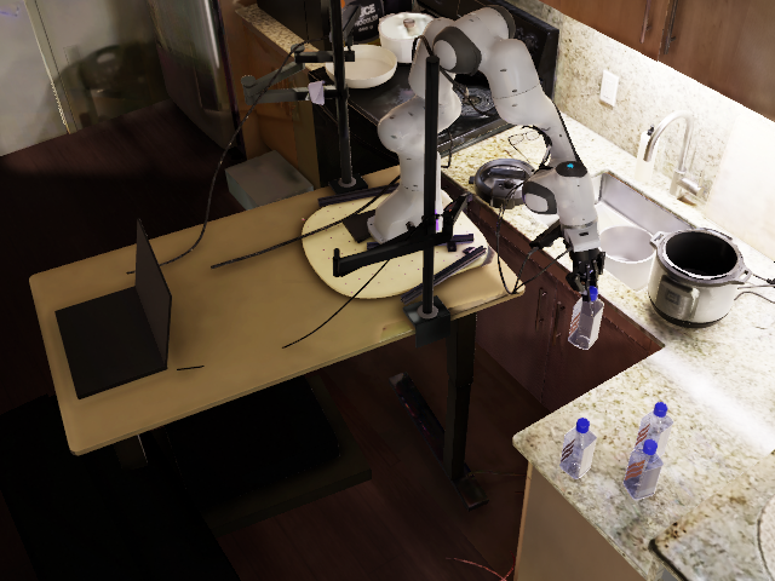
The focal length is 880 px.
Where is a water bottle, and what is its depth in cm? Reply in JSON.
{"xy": [650, 466], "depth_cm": 202.9}
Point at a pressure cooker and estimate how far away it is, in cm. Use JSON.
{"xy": [696, 265], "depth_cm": 261.7}
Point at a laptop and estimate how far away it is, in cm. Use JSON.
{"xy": [135, 321], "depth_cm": 226.5}
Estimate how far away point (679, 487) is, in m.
2.144
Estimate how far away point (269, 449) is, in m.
2.712
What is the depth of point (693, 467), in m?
2.184
